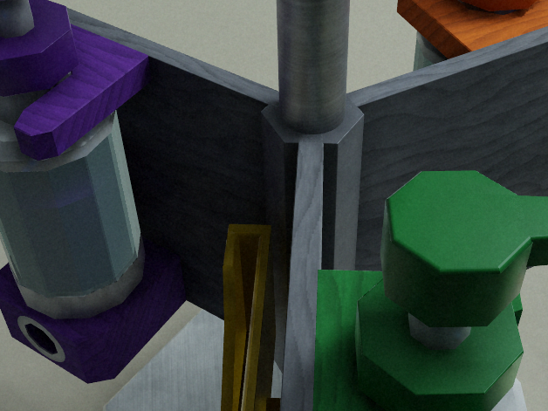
What is the distance between the camera and the pump bottle at (79, 243) (centimetres)?
Answer:
24.2
Nearer to camera: point (230, 67), or point (281, 283)?
Answer:
point (281, 283)
Checking: how far is point (522, 20) from my camera right now (centimetres)?
Answer:
23.1
Say the depth of point (412, 322). Use centimetres.
Answer:
14.1
What's the range from the camera to point (37, 55) (centimetres)?
Answer:
20.4
